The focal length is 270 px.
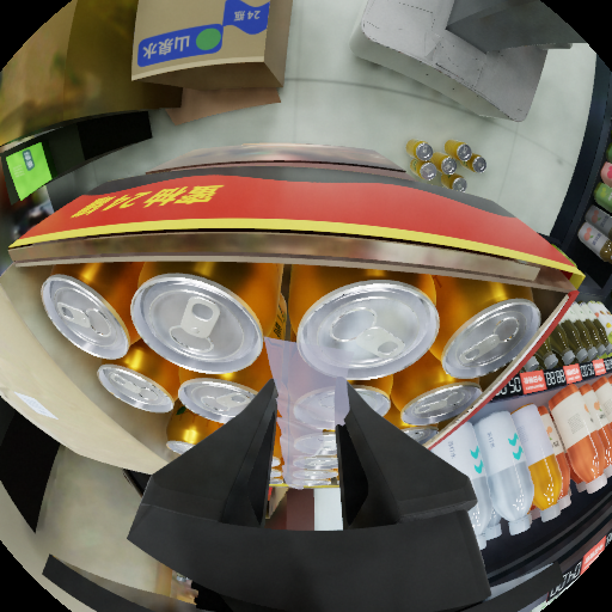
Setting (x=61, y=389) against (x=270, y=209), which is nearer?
(x=270, y=209)

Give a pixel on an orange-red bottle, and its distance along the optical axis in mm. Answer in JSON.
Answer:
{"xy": [574, 407], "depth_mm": 250}

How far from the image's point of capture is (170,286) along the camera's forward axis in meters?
0.09

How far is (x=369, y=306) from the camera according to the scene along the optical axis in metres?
0.09

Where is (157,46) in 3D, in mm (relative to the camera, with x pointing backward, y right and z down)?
(-255, -268, -468)

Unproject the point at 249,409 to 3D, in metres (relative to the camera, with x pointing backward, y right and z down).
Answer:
(-0.082, -0.019, 0.034)

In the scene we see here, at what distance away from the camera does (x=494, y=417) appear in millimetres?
293

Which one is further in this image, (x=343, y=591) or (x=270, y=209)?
(x=270, y=209)

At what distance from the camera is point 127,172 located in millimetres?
747

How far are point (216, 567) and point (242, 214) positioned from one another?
3.55 inches

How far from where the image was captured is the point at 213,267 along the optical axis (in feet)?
0.29

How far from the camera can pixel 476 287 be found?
0.317 feet

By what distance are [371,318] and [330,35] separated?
0.89 meters

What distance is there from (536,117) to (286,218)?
3.948 ft

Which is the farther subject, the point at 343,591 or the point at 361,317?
the point at 361,317

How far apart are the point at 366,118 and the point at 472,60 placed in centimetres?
38.4

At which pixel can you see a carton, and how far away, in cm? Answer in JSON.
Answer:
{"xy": [261, 158], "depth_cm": 28.5}

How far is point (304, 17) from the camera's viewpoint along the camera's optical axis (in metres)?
0.44

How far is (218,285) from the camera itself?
0.277 feet

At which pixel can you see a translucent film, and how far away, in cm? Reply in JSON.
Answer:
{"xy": [306, 372], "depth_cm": 7.2}
